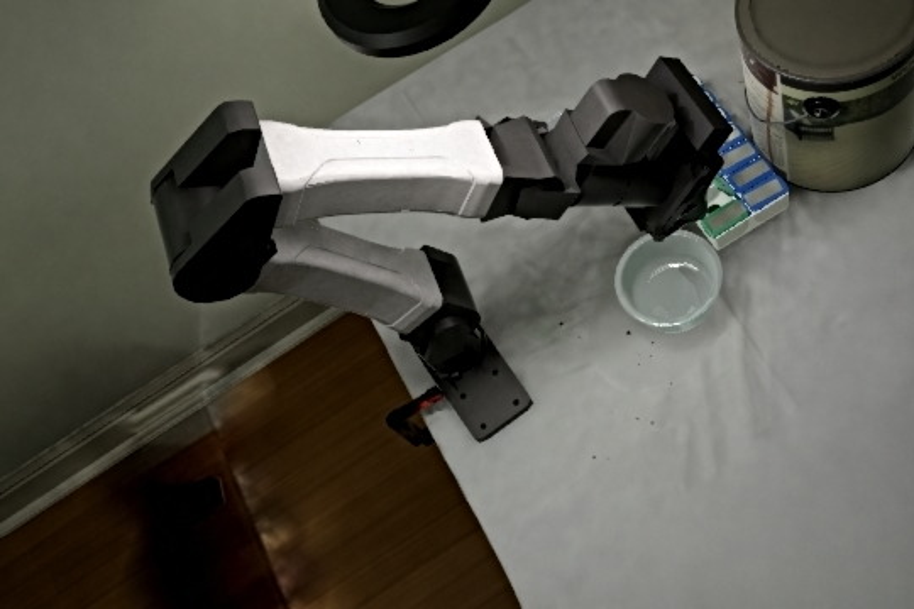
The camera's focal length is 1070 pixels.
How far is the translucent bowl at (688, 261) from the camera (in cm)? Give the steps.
Physical size ≈ 10.5 cm
Opposite edges: (623, 255), (715, 302)
Size in pixels = sqrt((715 - 623)^2 + (302 - 255)^2) = 103 px
Distance = focal length * physical size / size in pixels = 1070 * 10.5 / 103 = 109.1 cm
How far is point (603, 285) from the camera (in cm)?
109.9
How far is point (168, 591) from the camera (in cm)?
190.3
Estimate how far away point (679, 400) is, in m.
1.029
